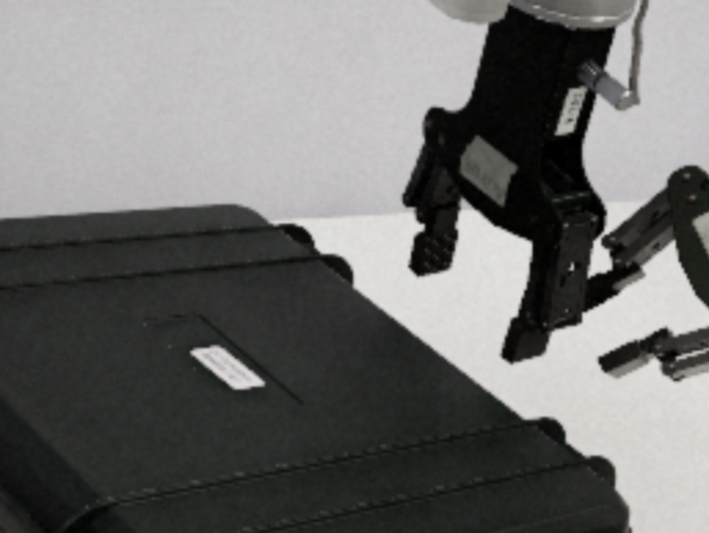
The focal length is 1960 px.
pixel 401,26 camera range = 1212 millimetres
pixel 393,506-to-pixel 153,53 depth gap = 443 millimetres
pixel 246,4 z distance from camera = 1140 millimetres
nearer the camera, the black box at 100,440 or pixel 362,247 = the black box at 100,440
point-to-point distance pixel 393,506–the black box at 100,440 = 102 millimetres
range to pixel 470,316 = 1154 millimetres
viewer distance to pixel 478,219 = 1296 millimetres
